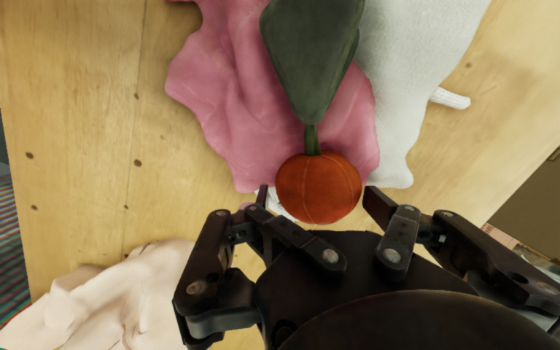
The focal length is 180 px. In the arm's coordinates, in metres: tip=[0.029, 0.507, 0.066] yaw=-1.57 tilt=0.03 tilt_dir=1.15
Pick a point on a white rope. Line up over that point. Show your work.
White rope: pixel (442, 98)
Going straight down, the gripper lands at: (310, 181)
Error right in the picture ≈ 0.125 m
Error up in the picture ≈ 0.082 m
Picture right, in the arm's axes = (cos(yaw), sin(yaw)) = (cos(-1.57), sin(-1.57)) = (0.001, -1.000)
Picture up, in the arm's axes = (-sin(yaw), cos(yaw)) = (1.000, 0.001)
Move = error right * picture right + error up * picture up = 0.125 * (0.001, -1.000) + 0.082 * (1.000, 0.001) = (0.082, -0.125) m
Goal = tip + move = (0.029, 0.507) + (0.082, -0.125) = (0.111, 0.382) m
Distance to move = sqrt(0.082^2 + (-0.125)^2) = 0.149 m
Lined up before moving (within 0.02 m)? 0.149 >= 0.02, so no
